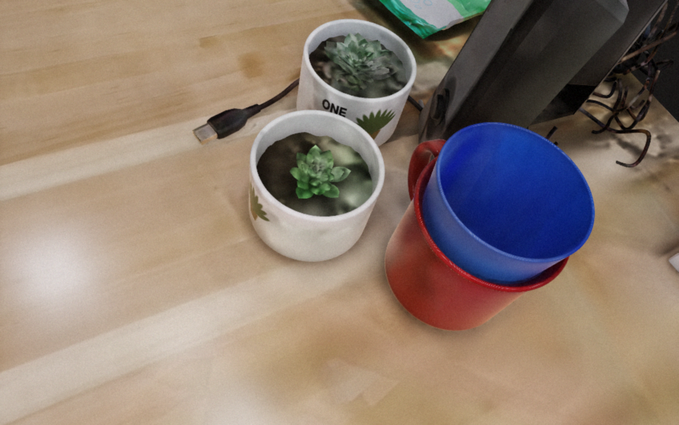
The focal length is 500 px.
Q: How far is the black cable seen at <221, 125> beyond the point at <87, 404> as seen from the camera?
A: I'd say 94 mm.
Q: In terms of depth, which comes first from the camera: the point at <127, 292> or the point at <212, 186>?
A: The point at <127, 292>, I think.
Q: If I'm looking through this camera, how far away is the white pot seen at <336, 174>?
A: The camera is 303 mm from the white pot seen at <336, 174>.
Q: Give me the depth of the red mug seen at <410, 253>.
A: 277 mm or so.
